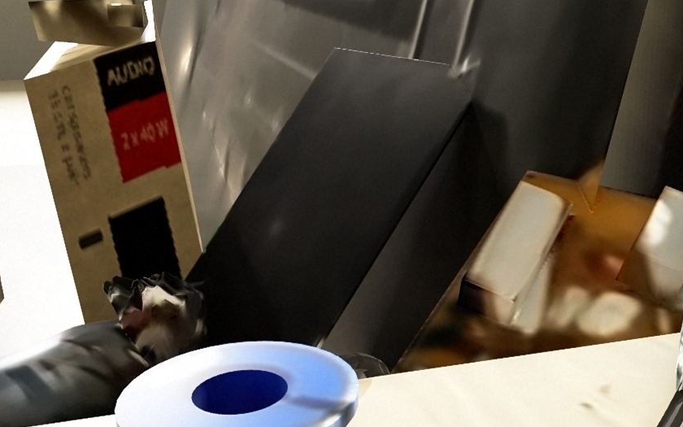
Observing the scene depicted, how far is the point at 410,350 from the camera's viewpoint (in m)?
0.350

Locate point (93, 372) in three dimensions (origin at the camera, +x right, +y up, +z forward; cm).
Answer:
(-14.9, -9.5, 55.1)

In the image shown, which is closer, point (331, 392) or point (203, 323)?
point (331, 392)

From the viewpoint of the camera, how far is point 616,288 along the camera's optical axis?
1.250ft

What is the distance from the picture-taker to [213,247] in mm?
641

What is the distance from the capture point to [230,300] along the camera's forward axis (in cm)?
59.6

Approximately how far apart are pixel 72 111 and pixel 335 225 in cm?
21.8

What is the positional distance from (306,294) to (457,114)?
0.141 meters

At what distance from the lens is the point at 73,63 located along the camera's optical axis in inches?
25.14

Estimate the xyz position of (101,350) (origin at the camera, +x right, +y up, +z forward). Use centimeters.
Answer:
(-14.9, -8.5, 56.6)

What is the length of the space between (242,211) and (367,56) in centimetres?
13.9

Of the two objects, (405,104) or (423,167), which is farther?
(405,104)

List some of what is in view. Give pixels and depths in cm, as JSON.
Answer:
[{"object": "black panel", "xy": [273, 286], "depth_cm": 57.1}]

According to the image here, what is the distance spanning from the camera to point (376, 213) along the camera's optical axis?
53.4 centimetres

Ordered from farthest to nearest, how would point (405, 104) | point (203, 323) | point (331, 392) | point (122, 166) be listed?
point (122, 166)
point (203, 323)
point (405, 104)
point (331, 392)

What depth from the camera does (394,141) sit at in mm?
555

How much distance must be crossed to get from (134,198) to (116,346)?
125 mm

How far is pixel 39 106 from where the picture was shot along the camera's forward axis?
639 millimetres
